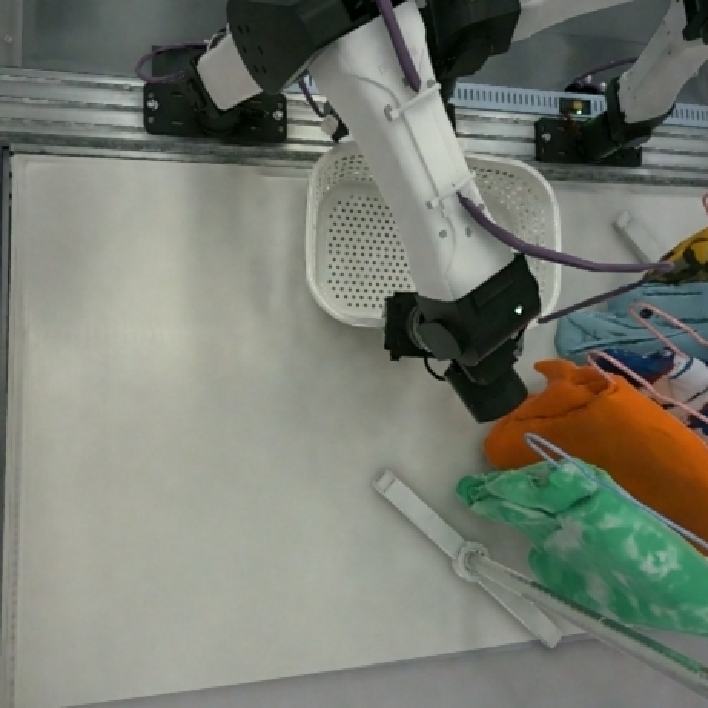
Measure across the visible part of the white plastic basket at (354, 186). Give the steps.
Real span: about 22.6 cm
Edges: (319, 158), (375, 326)
Apparent span = sqrt((375 - 319)^2 + (326 - 158)^2) = 177 px
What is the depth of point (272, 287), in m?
0.674
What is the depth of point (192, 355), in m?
0.648
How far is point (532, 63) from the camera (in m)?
0.774
